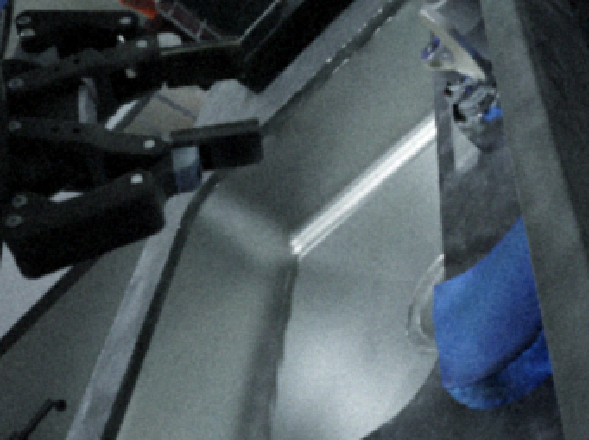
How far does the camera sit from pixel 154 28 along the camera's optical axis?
101.3 centimetres

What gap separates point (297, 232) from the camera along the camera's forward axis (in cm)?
101.5

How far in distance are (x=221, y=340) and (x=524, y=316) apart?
1.937 ft

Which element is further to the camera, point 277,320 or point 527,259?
point 277,320

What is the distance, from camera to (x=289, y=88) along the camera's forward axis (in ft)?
3.066

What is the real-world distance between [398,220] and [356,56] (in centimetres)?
18.0

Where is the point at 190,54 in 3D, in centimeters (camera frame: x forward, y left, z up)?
(38.4, 4.8, 7.7)

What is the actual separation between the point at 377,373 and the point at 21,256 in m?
0.454

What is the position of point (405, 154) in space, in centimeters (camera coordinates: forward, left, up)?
(91.9, -12.3, 7.3)

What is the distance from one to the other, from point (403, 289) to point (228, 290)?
0.243 m

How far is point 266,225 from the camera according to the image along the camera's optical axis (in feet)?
3.334

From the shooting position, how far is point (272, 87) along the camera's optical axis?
1.006 metres

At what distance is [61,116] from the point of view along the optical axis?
1.183ft

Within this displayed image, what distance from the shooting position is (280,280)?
99.7cm

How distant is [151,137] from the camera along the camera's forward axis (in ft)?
1.139

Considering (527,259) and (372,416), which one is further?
(372,416)

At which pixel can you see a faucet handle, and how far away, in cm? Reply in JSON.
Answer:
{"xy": [446, 54], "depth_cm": 43.6}
